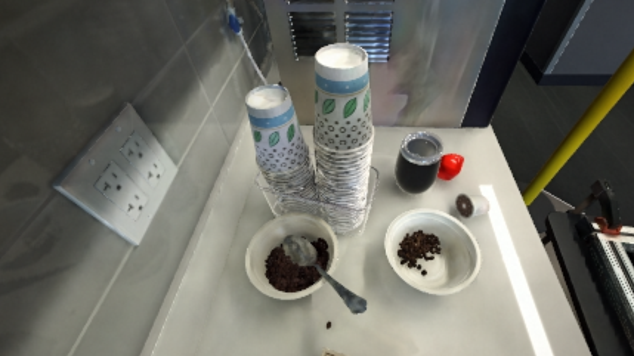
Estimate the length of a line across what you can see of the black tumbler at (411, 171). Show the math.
Real size ≈ 8.2 cm
Edge pixels: (394, 166), (435, 178)
Size in pixels = √((435 - 394)² + (178 - 166)²) = 43 px
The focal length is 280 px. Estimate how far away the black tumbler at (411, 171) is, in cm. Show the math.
Depth = focal length × real size / size in pixels = 280 × 8.2 / 43 = 53.4 cm
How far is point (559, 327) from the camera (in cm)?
44.0
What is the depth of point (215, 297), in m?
0.48
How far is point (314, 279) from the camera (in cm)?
46.5
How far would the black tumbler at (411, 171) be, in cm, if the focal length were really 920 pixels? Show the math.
Depth = focal length × real size / size in pixels = 920 × 8.2 / 43 = 175.4 cm
